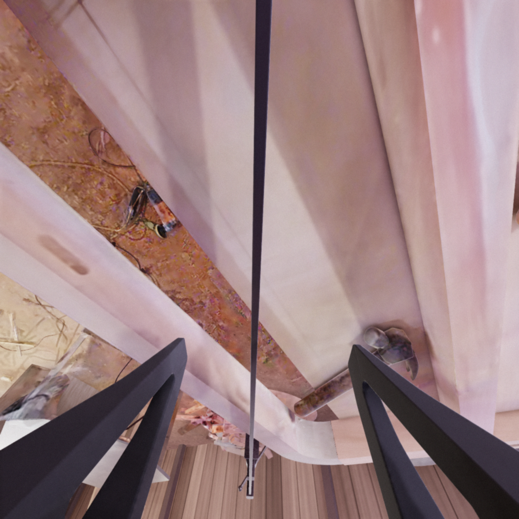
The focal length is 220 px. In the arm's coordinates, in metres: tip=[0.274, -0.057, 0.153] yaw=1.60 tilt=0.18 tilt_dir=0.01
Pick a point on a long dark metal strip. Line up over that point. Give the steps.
Long dark metal strip: pixel (262, 16)
Going straight down, the gripper lands at: (268, 209)
Offset right in the picture: about -0.006 m
Offset up in the picture: about 0.121 m
Picture right, in the arm's axes = (cos(yaw), sin(yaw)) = (cos(1.60), sin(1.60)) = (-0.029, 1.000)
Picture up, in the arm's axes = (-sin(yaw), cos(yaw)) = (-1.000, -0.029)
Move = offset right * picture right + offset up * picture up = -0.006 * (-0.029, 1.000) + 0.121 * (-1.000, -0.029) = (-0.121, -0.010) m
Goal = tip + move = (0.274, -0.057) + (-0.121, -0.010) = (0.153, -0.067) m
Length of the move = sqrt((-0.121)^2 + (-0.010)^2) = 0.121 m
Lined up to begin with (within 0.02 m)? 0.121 >= 0.02, so no
